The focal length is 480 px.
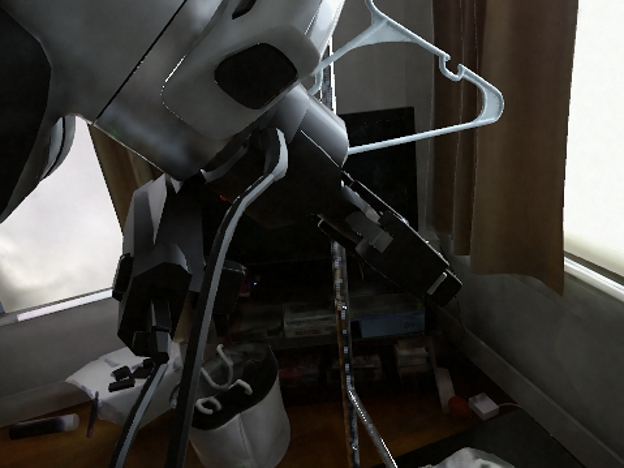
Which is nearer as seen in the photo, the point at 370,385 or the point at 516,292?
the point at 516,292

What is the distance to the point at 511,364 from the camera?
2019 millimetres

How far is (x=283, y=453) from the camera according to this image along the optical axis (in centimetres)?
189.5

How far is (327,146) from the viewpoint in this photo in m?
0.241

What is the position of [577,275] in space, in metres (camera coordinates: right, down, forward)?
(0.811, 0.127, 1.417)

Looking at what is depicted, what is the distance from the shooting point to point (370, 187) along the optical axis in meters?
1.924

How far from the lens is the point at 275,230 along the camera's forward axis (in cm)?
202.4

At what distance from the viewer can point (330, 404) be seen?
2.136 meters

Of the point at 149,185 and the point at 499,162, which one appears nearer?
the point at 149,185

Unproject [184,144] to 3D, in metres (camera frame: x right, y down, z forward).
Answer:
(-0.056, -0.039, 0.211)

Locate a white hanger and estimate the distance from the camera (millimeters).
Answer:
(494, 107), 634 millimeters

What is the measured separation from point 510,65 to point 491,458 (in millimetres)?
1087

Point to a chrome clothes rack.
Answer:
(347, 374)

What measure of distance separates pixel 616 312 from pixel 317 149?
145.8 cm

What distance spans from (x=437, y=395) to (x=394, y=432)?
0.288 meters

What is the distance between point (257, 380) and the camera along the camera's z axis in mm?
1769

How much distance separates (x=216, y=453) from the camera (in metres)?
1.713

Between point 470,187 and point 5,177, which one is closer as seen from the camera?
point 5,177

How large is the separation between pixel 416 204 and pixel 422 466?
1010 mm
